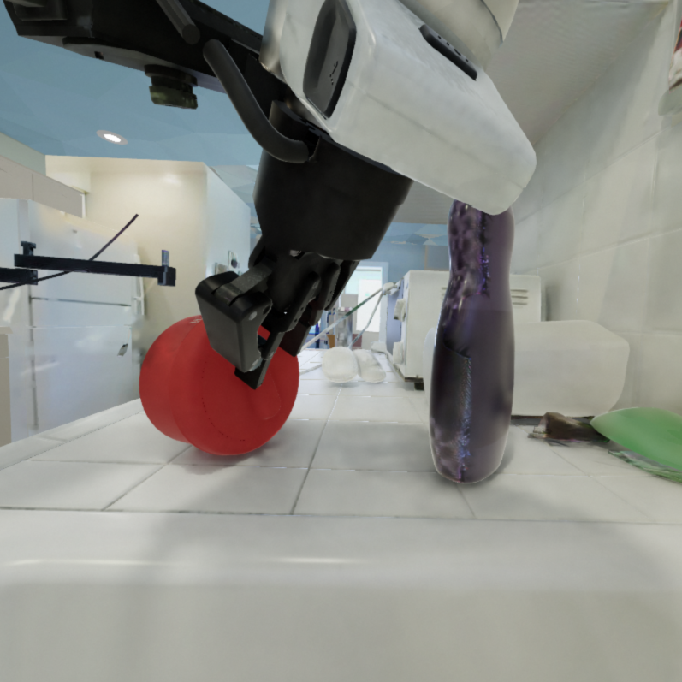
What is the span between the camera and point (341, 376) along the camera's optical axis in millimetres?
505

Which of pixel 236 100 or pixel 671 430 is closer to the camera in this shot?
pixel 236 100

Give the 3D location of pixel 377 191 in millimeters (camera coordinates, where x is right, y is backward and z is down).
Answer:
(17, -131, -67)

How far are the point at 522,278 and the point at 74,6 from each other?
52.3cm

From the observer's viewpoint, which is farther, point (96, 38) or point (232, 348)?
point (232, 348)

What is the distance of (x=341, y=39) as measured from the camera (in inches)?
2.80

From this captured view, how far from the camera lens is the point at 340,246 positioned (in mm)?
146

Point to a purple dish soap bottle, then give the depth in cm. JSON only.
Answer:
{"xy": [459, 453], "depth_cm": 19.6}

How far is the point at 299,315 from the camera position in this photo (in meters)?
0.191

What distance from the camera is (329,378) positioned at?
510 millimetres

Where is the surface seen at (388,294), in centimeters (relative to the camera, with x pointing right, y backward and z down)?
(13.5, -80.4, -13.0)

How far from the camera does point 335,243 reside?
0.473ft

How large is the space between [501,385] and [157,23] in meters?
0.250

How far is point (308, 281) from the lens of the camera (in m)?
0.175

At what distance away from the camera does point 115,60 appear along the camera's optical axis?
13.1 centimetres

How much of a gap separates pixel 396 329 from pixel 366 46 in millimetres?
562

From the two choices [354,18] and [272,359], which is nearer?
[354,18]

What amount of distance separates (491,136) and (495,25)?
60mm
